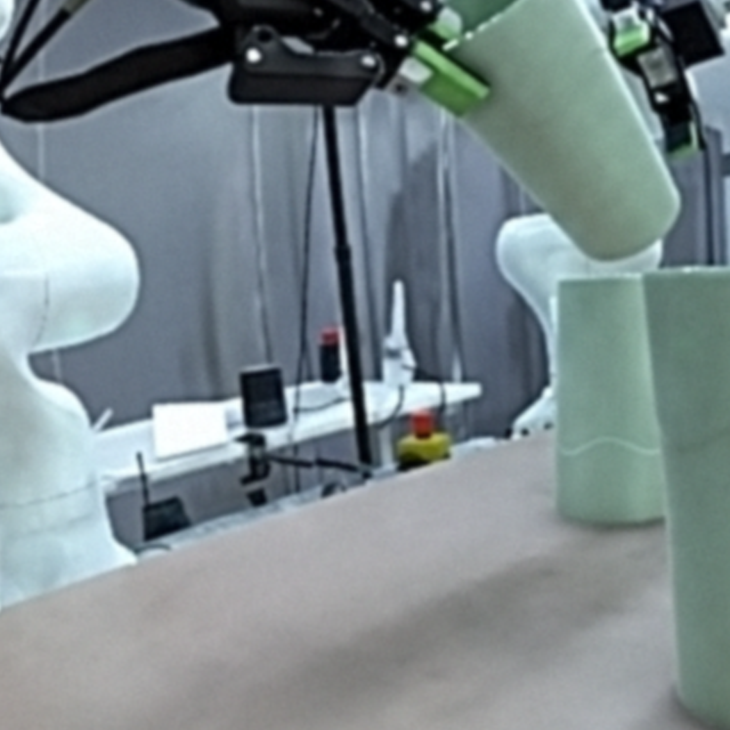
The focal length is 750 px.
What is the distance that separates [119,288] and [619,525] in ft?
1.535

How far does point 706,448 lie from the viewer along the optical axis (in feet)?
0.675

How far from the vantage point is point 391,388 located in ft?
5.356

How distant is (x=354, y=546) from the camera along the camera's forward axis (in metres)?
0.479

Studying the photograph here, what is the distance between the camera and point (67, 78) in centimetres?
28.0

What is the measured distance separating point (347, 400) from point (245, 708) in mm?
1223

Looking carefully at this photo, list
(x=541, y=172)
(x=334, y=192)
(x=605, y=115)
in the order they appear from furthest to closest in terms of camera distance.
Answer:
(x=334, y=192), (x=541, y=172), (x=605, y=115)

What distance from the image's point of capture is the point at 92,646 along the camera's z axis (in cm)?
36.7

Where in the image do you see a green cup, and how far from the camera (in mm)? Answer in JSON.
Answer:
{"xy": [564, 76], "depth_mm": 312}

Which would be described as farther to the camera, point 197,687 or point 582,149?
point 582,149

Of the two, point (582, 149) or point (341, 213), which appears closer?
point (582, 149)

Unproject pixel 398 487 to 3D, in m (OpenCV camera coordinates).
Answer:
(0.027, 0.102, 0.618)

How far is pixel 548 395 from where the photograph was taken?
1.133m

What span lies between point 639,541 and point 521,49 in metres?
0.289

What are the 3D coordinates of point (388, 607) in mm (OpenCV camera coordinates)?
(10, 125, 372)

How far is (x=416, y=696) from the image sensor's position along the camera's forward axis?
0.279 m

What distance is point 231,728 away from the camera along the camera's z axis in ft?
0.892

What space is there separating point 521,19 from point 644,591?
0.920 feet
